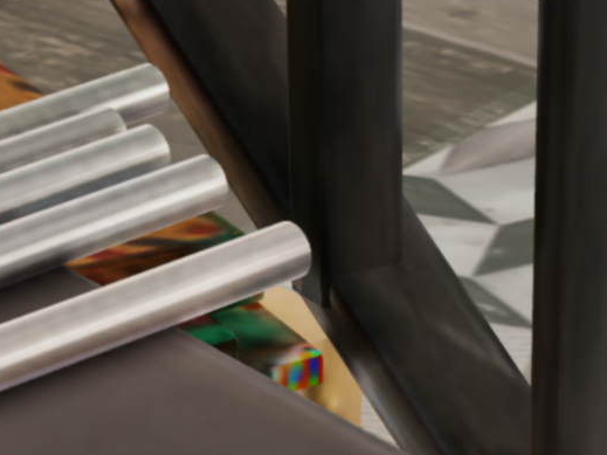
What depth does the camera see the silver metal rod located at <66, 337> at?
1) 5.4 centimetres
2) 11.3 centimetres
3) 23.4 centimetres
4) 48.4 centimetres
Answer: 4) 48.4 centimetres
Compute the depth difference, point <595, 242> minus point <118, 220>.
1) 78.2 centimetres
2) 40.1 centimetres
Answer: 2) 40.1 centimetres
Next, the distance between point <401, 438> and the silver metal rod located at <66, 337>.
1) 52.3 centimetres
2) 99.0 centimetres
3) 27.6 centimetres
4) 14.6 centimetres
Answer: 1) 52.3 centimetres
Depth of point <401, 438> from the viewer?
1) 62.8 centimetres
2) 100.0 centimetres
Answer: 2) 100.0 centimetres
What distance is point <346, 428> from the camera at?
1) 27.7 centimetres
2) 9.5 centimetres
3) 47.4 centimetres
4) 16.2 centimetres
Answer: 3) 47.4 centimetres
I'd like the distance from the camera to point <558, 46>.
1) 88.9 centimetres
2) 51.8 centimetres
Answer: 1) 88.9 centimetres
